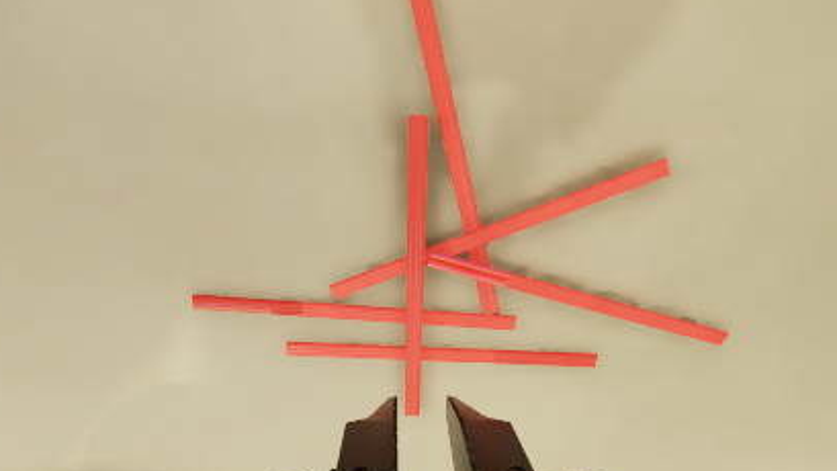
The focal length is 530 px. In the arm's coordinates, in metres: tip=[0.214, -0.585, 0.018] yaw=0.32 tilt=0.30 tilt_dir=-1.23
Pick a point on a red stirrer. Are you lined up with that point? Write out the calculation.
Red stirrer: at (414, 371)
Where the gripper would land: (415, 327)
Offset right in the picture ~ -0.001 m
Offset up in the picture ~ -0.022 m
Picture right, in the arm's axes = (cos(yaw), sin(yaw)) = (cos(0.32), sin(0.32)) = (0.949, 0.315)
Picture up, in the arm's axes = (-sin(yaw), cos(yaw)) = (-0.315, 0.949)
Move = offset right * picture right + offset up * picture up = -0.001 * (0.949, 0.315) + (-0.022) * (-0.315, 0.949) = (0.006, -0.021) m
Goal = tip + move = (0.214, -0.585) + (0.006, -0.021) = (0.220, -0.606) m
Distance to move = sqrt(0.006**2 + (-0.021)**2) = 0.022 m
Lined up (within 0.02 m)? 0.022 >= 0.02, so no
